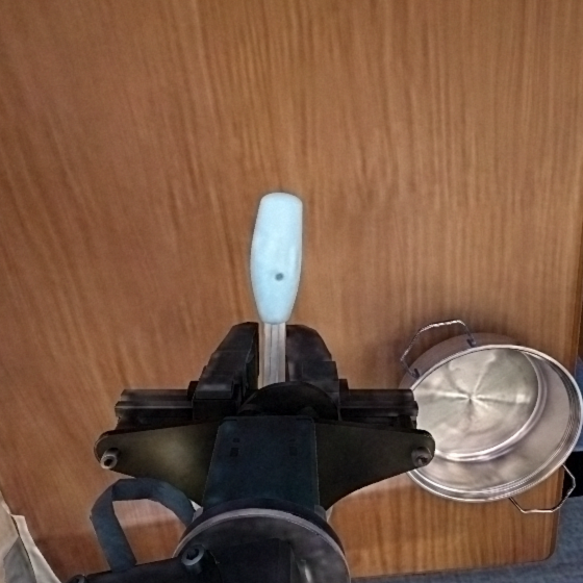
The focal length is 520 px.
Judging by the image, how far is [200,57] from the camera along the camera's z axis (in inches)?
9.34

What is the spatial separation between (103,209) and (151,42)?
0.274 feet

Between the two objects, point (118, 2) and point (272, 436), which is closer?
point (272, 436)

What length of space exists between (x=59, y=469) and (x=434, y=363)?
235mm

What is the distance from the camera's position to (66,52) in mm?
235

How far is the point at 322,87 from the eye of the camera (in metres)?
0.243

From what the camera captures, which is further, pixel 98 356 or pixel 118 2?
pixel 98 356

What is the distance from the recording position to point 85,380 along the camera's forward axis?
0.302 m

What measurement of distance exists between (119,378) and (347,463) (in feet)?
0.602

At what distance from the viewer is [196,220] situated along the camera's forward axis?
26.7 centimetres

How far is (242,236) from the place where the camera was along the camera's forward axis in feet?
0.888

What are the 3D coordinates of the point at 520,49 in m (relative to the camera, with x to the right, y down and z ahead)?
(0.105, -0.111, 0.238)

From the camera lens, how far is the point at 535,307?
0.948 ft

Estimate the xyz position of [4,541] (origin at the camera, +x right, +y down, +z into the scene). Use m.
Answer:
(-0.179, 0.156, 0.333)

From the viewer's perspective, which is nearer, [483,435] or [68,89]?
[68,89]

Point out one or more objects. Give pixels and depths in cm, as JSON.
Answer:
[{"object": "silver dish", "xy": [476, 411], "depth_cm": 31.4}]

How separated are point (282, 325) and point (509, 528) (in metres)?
0.254

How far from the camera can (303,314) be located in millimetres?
288
